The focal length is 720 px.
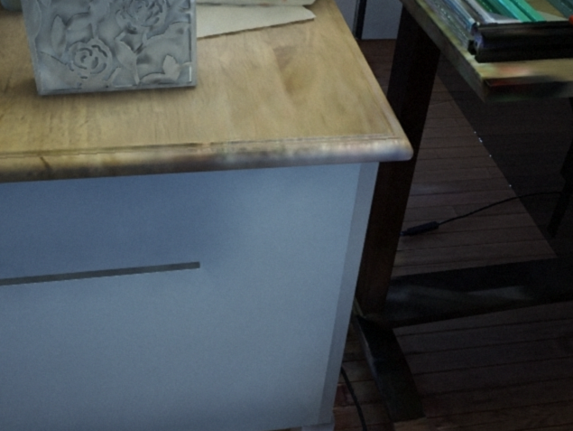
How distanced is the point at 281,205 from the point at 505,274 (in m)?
1.09

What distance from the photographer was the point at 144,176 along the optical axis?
2.300 feet

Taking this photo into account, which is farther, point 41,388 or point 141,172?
point 41,388

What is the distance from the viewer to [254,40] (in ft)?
2.79

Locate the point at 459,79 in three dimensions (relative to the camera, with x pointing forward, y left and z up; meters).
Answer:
(2.690, -0.648, 0.506)

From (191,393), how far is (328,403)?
0.656ft

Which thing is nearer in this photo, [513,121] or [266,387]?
[266,387]

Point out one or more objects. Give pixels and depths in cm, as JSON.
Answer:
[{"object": "napkin holder", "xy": [60, 2], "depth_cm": 67.2}, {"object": "white towel", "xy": [265, 6], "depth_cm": 91.3}]

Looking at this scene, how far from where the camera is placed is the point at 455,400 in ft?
5.17

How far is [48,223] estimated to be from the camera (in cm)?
71.7

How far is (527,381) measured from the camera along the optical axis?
5.338 feet

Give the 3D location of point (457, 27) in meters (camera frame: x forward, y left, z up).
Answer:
(0.986, -0.234, 0.257)

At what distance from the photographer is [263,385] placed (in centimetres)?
96.0

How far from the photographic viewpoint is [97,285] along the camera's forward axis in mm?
784

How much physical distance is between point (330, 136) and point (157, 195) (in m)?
0.18

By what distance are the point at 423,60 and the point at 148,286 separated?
2.065 feet

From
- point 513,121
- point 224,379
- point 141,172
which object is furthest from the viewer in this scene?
point 513,121

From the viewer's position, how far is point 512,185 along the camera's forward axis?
220.0cm
